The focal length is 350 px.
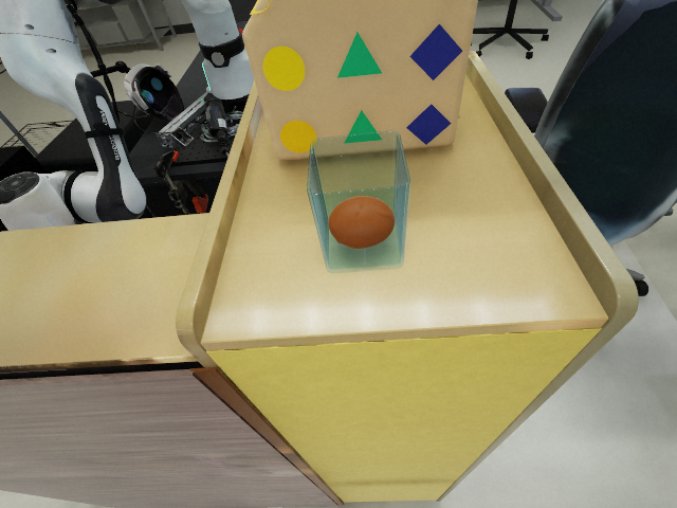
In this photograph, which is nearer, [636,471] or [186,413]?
[186,413]

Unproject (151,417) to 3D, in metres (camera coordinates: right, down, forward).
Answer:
(-0.176, 0.154, 0.327)

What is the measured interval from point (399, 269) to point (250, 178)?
0.595 ft

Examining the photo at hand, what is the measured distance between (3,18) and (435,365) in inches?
30.22

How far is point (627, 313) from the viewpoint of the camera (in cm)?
20.6

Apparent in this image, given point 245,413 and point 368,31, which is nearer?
point 368,31

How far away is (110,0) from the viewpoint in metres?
0.60

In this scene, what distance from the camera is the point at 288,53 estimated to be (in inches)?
10.74

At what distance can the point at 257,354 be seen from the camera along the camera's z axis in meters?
0.24

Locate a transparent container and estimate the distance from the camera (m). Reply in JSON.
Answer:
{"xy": [345, 171], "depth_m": 0.255}

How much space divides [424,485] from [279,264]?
71.2cm

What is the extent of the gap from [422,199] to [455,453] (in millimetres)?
399

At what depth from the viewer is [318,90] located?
29.5 cm

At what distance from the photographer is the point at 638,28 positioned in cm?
53.9

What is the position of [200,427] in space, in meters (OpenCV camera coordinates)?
(-0.140, 0.176, 0.354)

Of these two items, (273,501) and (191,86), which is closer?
(273,501)

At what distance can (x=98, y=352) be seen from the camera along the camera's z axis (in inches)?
10.13

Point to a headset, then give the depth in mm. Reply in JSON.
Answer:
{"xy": [151, 98], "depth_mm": 1030}

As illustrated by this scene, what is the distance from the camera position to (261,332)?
0.23 metres
